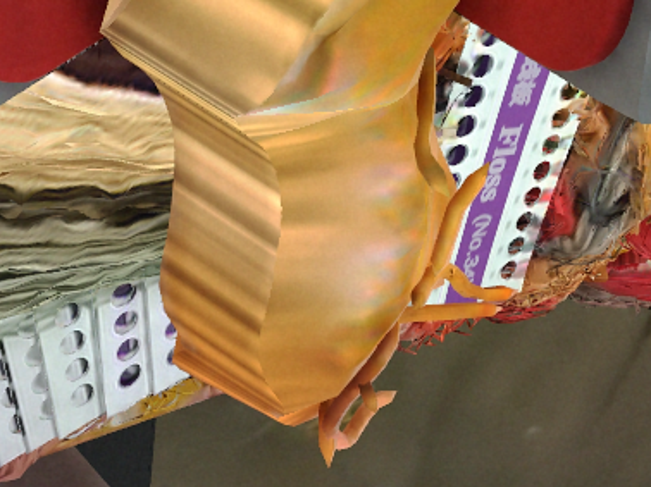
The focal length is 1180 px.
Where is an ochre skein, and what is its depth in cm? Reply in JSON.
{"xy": [267, 191], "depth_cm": 12.8}
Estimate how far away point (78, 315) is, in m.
0.434
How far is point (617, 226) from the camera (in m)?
0.569
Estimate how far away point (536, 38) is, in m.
0.109
